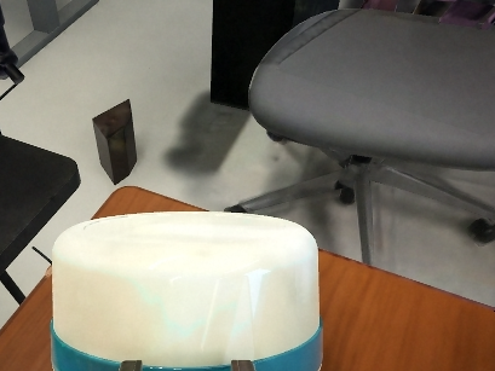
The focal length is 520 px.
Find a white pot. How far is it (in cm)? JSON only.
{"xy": [266, 283], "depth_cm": 18.9}
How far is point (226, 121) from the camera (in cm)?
167.8
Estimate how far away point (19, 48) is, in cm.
192.5
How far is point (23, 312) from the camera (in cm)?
31.8
